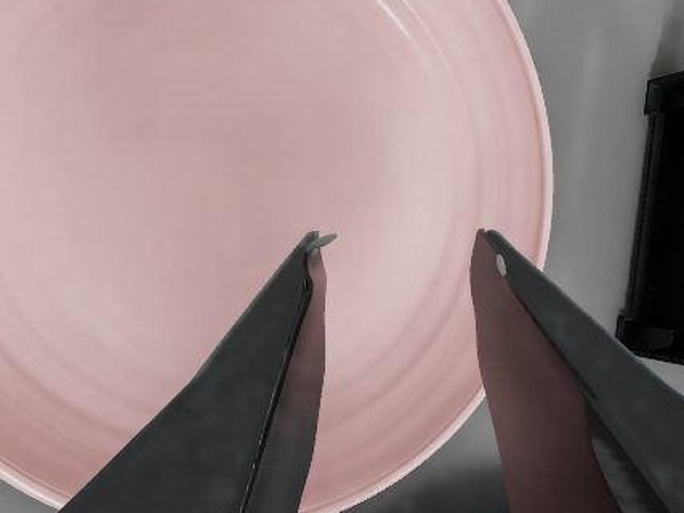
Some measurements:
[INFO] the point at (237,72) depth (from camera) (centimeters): 19.2
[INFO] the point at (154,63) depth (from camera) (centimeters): 18.2
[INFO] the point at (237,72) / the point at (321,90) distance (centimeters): 2.8
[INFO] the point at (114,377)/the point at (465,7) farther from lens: point at (465,7)
